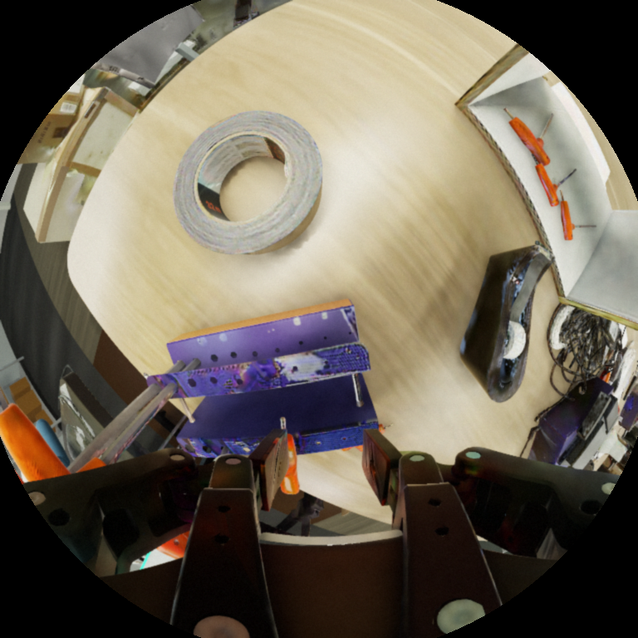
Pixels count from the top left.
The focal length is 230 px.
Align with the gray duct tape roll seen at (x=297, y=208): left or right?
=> left
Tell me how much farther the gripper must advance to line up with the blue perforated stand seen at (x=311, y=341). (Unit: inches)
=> 4 inches
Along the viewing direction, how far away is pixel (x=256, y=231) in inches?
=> 6 inches
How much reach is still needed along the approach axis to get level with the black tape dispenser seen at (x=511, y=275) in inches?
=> 2 inches
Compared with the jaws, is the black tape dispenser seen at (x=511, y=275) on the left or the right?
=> right
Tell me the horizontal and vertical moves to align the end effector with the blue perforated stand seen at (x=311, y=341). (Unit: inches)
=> 0 inches left; 2 inches up
